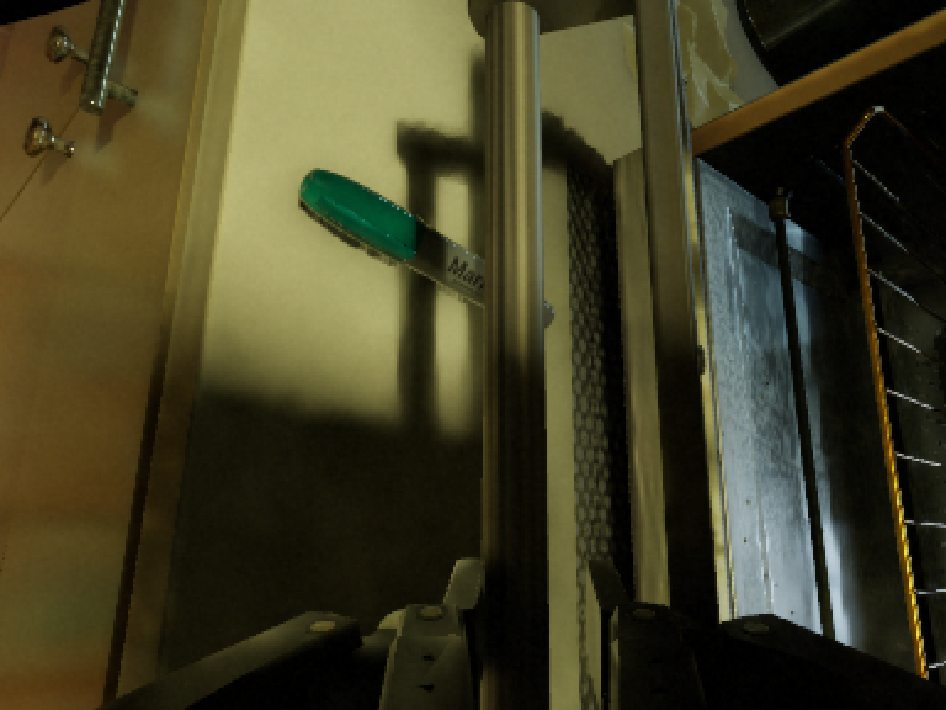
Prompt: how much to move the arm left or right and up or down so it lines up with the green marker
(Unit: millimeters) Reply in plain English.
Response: Move 58 mm left and 105 mm up to align with the green marker.

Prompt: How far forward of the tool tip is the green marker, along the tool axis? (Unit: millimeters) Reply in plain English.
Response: 117 mm more.

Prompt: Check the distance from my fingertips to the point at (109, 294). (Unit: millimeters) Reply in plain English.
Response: I estimate 284 mm.

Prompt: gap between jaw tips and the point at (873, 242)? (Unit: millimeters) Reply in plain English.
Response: It's 408 mm.

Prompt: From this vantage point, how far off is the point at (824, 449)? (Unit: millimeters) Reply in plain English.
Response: Roughly 433 mm.

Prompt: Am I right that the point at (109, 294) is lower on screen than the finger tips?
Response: No.

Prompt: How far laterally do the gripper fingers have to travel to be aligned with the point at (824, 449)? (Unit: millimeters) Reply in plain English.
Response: 175 mm right.

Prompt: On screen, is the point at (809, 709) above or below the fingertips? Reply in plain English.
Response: The point at (809, 709) appears below the fingertips in the shot.

